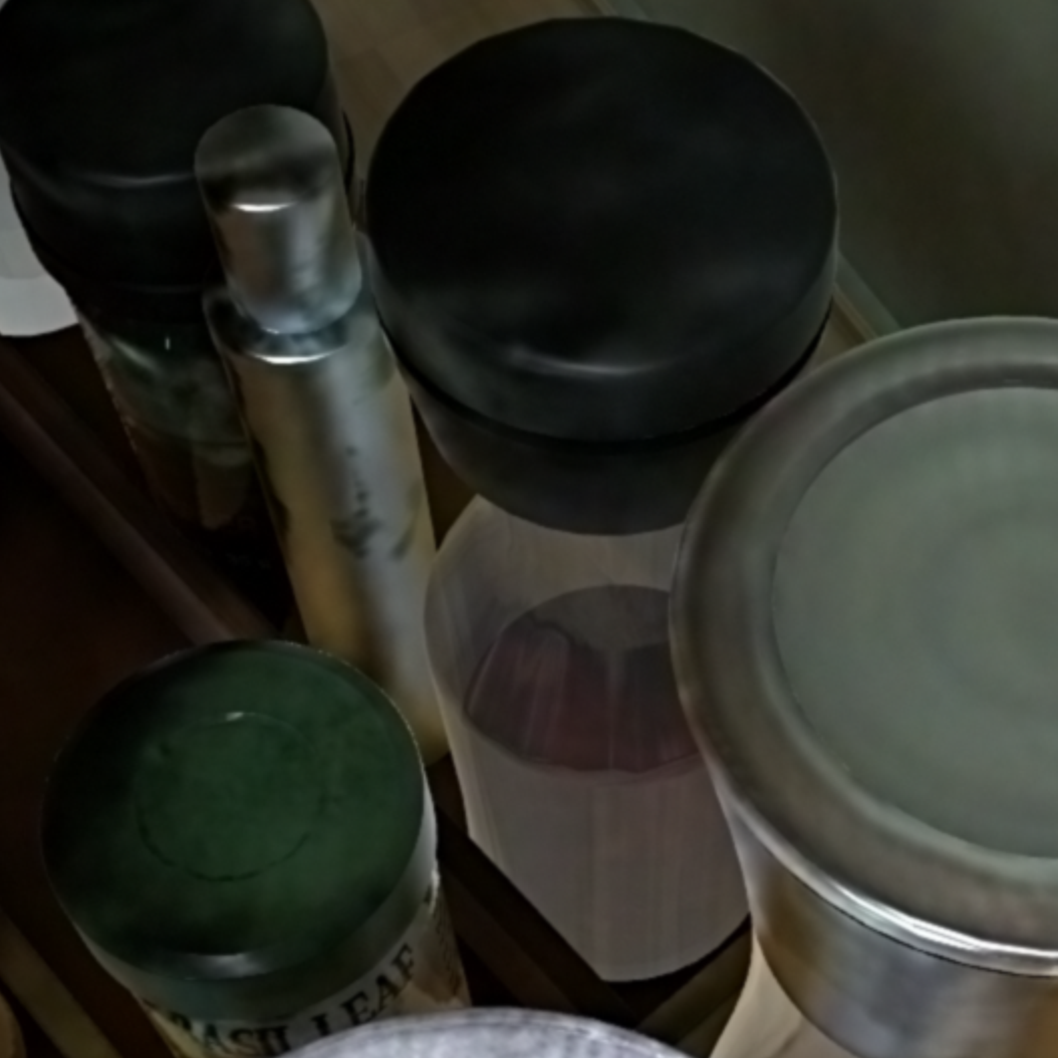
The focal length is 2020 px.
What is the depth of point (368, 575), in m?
0.306
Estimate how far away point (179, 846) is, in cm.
24.8
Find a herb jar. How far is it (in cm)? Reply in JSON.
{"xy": [247, 888], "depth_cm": 24.6}
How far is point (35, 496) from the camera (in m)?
0.389
